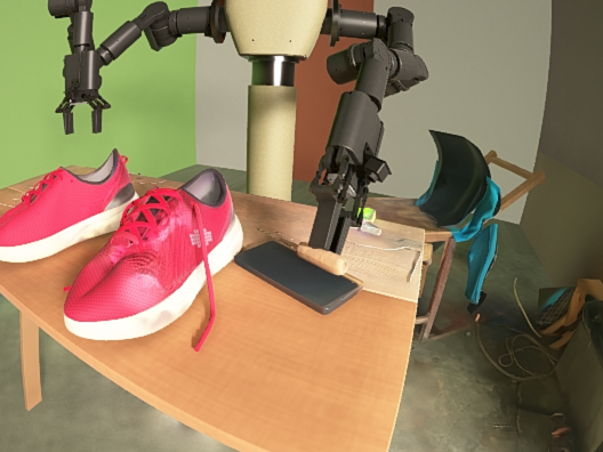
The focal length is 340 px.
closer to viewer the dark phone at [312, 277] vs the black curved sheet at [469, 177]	dark phone
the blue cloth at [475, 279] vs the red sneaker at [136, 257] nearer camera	red sneaker
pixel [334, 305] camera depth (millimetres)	359
